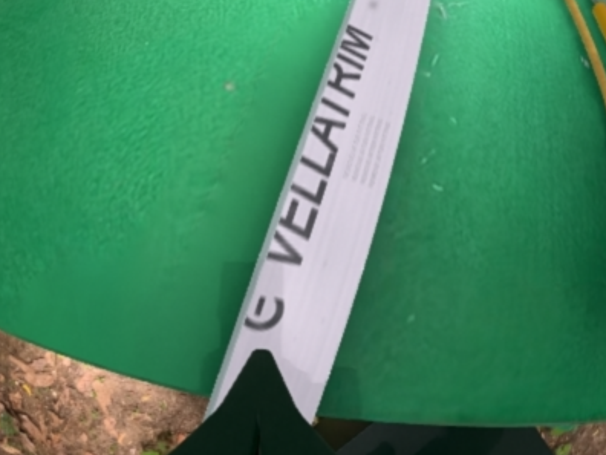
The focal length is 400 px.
**Question:** Which way is the long white trim profile at column 352, row 129 from the fingertips, left or right, and how far?
(A) right 3.6cm (B) left 3.6cm
**Answer:** A

**Question:** Which way is pixel column 345, row 209 from the fingertips, left or right, and how far?
(A) left 3.1cm (B) right 3.1cm
**Answer:** B

**Question:** Which way is pixel column 291, row 195 from the fingertips, left or right, and how far (cm)?
**Answer:** right 1.0cm

**Question:** Which way is pixel column 364, row 138 from the fingertips, left or right, and how far?
(A) right 4.1cm (B) left 4.1cm
**Answer:** A

**Question:** Along the direction of approach, how far does the long white trim profile at column 352, row 129 lie ahead of the tips?
(A) 8.0cm (B) 17.1cm
**Answer:** A

